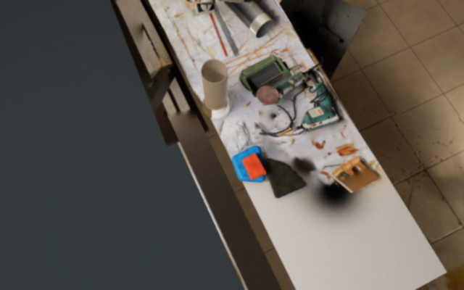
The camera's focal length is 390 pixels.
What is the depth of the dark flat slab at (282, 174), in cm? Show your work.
Real size ≈ 14.7 cm
Opposite edges: (277, 161), (291, 192)
Apparent size = √((291 − 277)² + (192 − 161)²) = 34 px
Distance = focal length × real size / apparent size = 390 × 14.7 / 34 = 168.6 cm
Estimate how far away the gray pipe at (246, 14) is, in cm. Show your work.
Real size ≈ 10.7 cm
Opposite edges: (240, 21), (257, 4)
Apparent size = √((257 − 240)² + (21 − 4)²) = 24 px
Distance = focal length × real size / apparent size = 390 × 10.7 / 24 = 173.9 cm
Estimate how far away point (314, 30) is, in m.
2.378
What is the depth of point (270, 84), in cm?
180.5
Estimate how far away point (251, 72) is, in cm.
181.1
